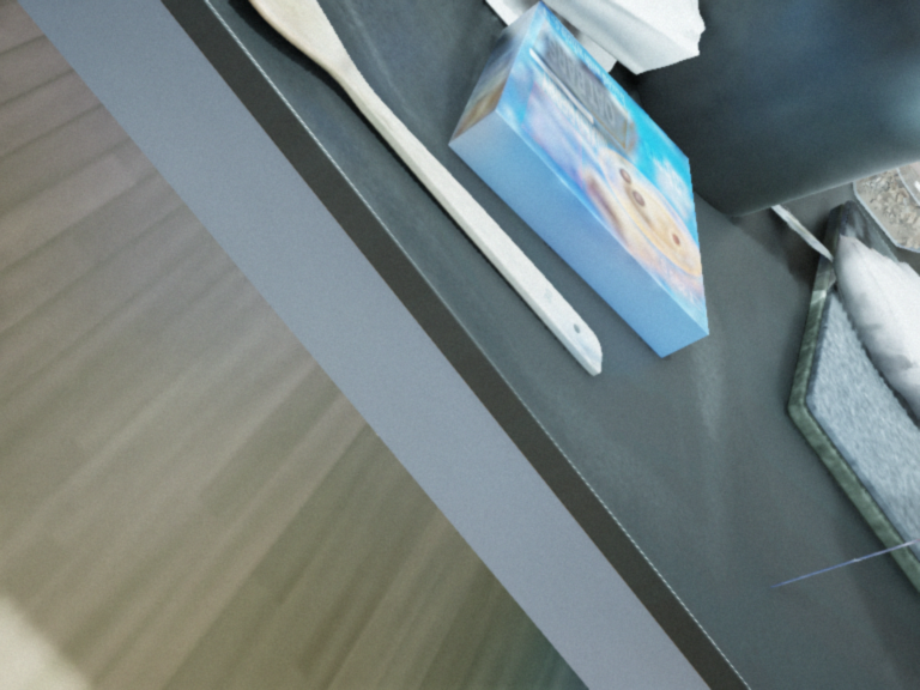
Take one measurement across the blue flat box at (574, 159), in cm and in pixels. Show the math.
Actual size ≈ 19.6 cm
Edges: (486, 64), (704, 297)
Apparent size = sqrt((704 - 486)^2 + (297 - 64)^2) = 319 px
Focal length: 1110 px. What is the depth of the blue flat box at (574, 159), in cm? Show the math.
Distance = focal length * actual size / apparent size = 1110 * 19.6 / 319 = 68.2 cm
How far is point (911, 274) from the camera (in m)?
1.01
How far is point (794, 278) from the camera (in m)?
0.93
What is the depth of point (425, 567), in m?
1.57
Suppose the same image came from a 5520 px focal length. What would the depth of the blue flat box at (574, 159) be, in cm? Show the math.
Distance = focal length * actual size / apparent size = 5520 * 19.6 / 319 = 339.2 cm
